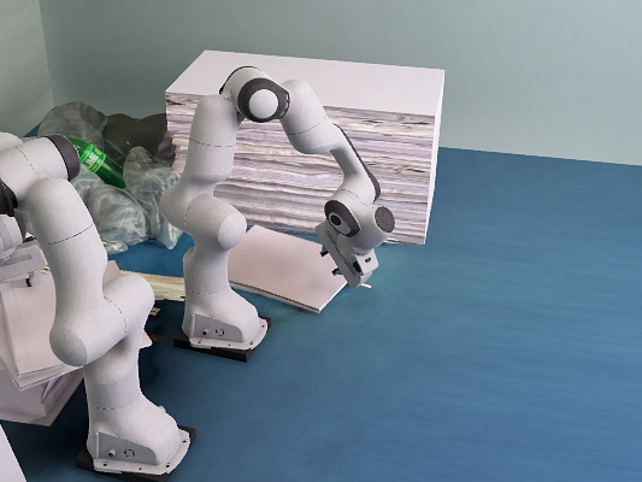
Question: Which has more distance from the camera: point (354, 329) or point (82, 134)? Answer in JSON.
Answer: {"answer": "point (82, 134)"}

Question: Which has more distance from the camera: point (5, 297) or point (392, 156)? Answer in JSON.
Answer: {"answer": "point (392, 156)"}

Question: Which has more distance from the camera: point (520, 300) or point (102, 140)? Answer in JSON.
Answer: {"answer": "point (102, 140)"}

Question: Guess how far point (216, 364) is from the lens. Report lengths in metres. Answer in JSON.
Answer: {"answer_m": 2.25}

